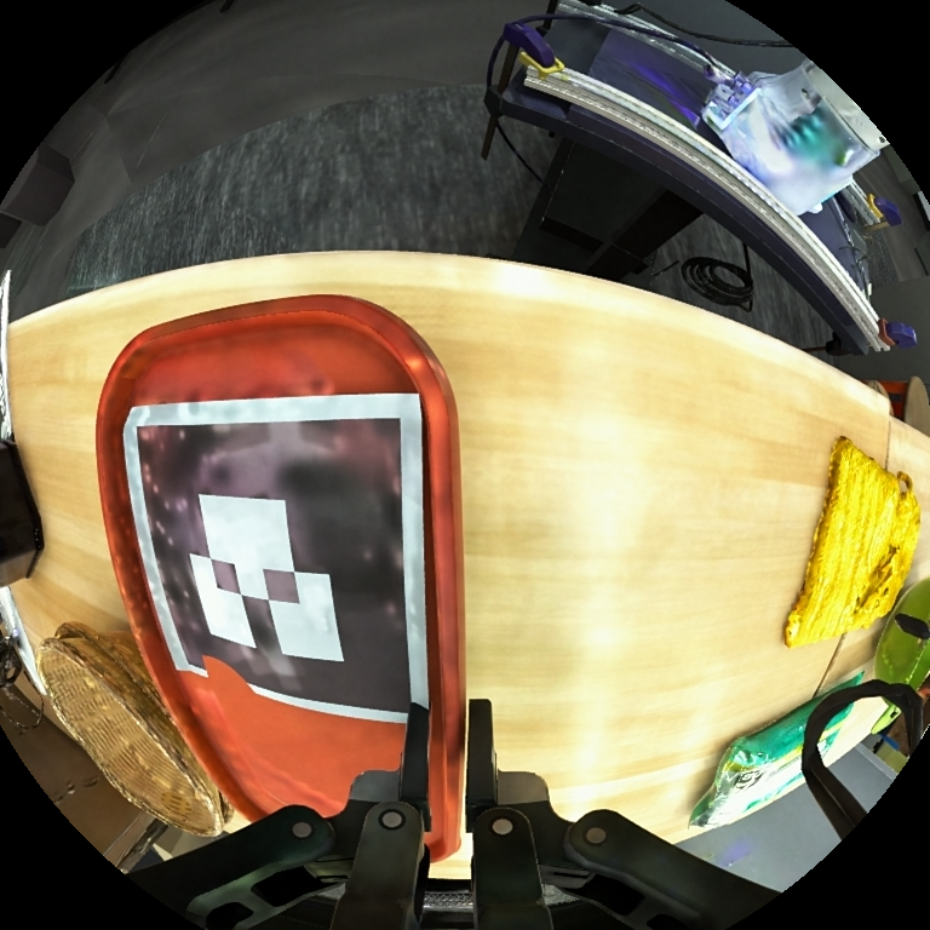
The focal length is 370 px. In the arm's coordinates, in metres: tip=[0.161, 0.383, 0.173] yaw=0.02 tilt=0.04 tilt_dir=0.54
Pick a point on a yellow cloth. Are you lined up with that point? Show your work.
Yellow cloth: at (861, 532)
Going straight down, the gripper lands at: (451, 595)
Error right in the image ≈ 0.358 m
Error up in the image ≈ 0.009 m
Image right, in the arm's axes = (cos(yaw), sin(yaw)) = (cos(0.02), sin(0.02)) = (1.000, 0.020)
Image up, in the arm's axes = (-sin(yaw), cos(yaw)) = (-0.020, 1.000)
Move = error right * image right + error up * image up = 0.358 * (1.000, 0.020) + 0.009 * (-0.020, 1.000) = (0.358, 0.016) m
New position = tip + move = (0.161, 0.383) + (0.358, 0.016) = (0.519, 0.399) m
Length of the move = sqrt(0.358^2 + 0.016^2) = 0.358 m
Lined up (within 0.02 m)? 0.358 >= 0.02, so no
